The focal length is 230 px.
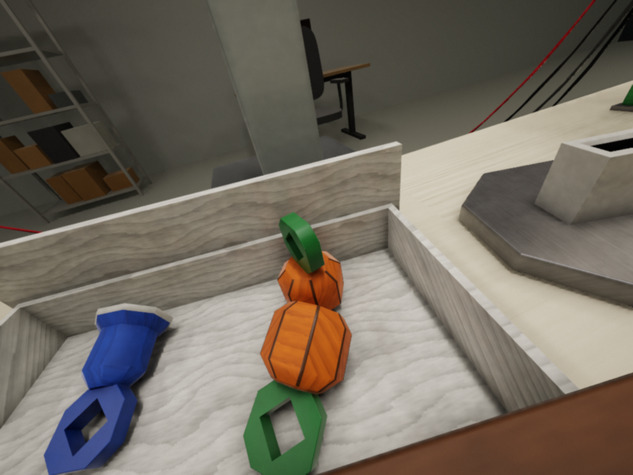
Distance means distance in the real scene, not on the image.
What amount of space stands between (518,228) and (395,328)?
0.104m

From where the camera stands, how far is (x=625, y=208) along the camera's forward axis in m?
0.128

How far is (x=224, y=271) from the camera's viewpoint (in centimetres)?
13.1

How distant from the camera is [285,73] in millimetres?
356

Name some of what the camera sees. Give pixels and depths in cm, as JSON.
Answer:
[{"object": "pumpkin", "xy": [314, 346], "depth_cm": 7.4}, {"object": "bell", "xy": [106, 377], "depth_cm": 9.3}]

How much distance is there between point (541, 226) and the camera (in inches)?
5.39

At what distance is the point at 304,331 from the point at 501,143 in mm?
327

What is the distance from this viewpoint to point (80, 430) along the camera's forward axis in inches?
3.58

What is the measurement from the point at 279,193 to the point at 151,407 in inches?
4.27

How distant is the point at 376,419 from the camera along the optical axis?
0.080 metres

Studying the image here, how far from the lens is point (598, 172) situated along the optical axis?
4.54 inches

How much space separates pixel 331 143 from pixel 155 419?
722 mm

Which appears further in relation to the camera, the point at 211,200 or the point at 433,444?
the point at 211,200

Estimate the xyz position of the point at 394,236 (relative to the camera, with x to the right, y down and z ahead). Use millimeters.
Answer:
(45, -1, 130)

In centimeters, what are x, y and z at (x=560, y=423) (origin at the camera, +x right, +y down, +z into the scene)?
(2.7, 2.0, 2.5)

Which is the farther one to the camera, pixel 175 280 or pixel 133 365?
pixel 175 280

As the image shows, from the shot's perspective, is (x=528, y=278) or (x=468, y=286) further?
(x=528, y=278)

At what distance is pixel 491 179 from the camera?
0.612ft
